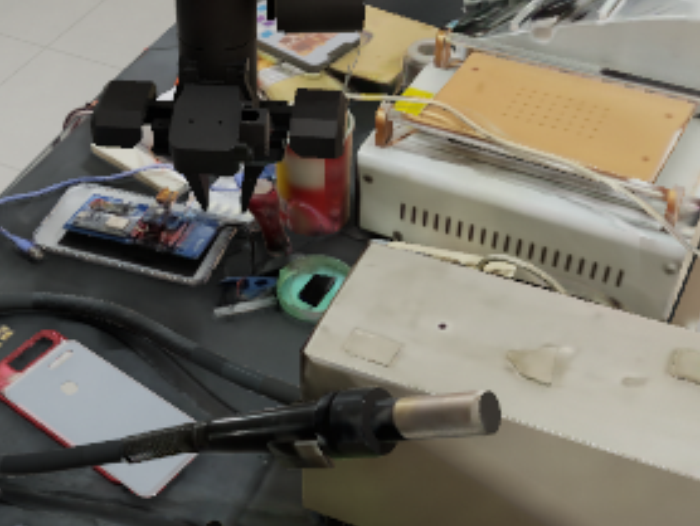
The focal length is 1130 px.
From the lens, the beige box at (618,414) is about 66.2 cm away.
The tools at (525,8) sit 107.6 cm from the camera.
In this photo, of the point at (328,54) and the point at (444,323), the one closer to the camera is the point at (444,323).
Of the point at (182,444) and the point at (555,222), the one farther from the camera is the point at (555,222).
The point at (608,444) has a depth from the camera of 64.6 cm.
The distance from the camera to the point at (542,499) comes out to 69.3 cm.
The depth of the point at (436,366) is 68.2 cm.
